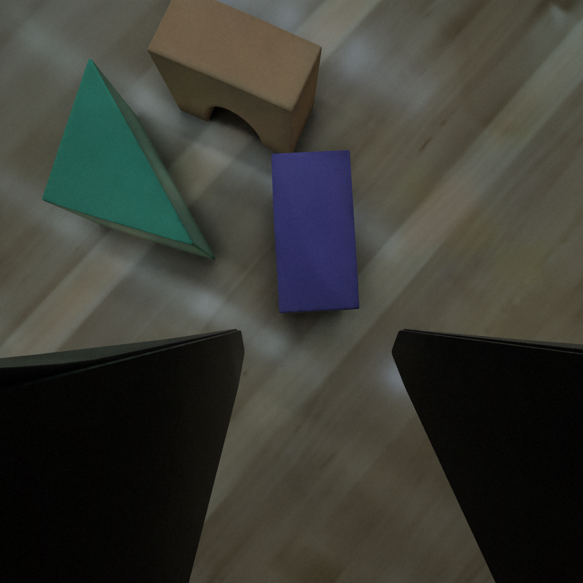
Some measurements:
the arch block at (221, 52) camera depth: 0.122 m.
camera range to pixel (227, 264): 0.154 m.
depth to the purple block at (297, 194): 0.119 m.
